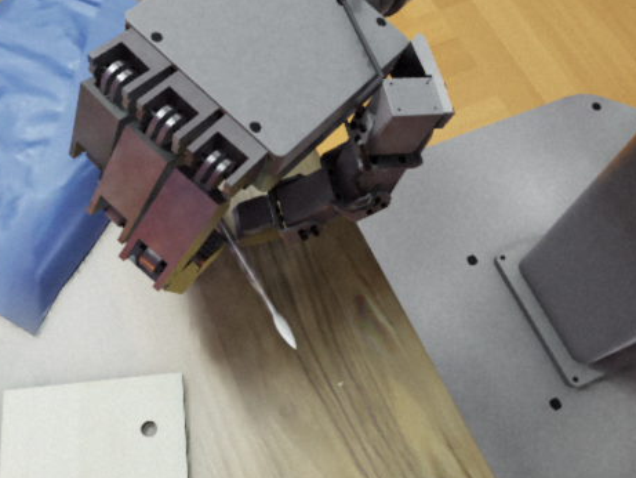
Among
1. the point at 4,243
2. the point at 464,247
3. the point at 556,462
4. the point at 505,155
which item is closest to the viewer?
the point at 4,243

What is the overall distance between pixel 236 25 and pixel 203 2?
1.9cm

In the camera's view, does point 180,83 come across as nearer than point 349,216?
Yes

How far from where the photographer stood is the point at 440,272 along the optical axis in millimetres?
800

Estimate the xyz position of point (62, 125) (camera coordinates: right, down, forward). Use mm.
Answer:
(-175, -78, 449)

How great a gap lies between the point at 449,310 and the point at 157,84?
0.566 meters

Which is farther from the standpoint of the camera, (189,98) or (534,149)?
(534,149)

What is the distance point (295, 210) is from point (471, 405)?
455 mm

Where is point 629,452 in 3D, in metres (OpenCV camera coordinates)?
(0.337, 0.231, 0.727)

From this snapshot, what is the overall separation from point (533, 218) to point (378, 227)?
0.640 ft

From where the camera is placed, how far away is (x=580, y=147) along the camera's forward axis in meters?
0.893

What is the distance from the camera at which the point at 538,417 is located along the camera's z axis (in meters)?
0.735

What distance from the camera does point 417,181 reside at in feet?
2.792

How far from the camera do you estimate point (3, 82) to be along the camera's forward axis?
46.7 cm

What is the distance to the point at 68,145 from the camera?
43.9 centimetres

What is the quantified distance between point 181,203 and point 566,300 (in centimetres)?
55.5

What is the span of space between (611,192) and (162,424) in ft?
1.447

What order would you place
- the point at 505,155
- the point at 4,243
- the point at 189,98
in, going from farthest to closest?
the point at 505,155 → the point at 4,243 → the point at 189,98

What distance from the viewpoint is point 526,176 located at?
867mm

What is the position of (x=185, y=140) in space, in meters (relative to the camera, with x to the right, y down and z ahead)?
(-0.056, -0.042, 0.280)

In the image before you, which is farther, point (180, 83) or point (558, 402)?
point (558, 402)

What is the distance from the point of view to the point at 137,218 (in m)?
0.304

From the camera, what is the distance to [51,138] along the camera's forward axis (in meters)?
0.443
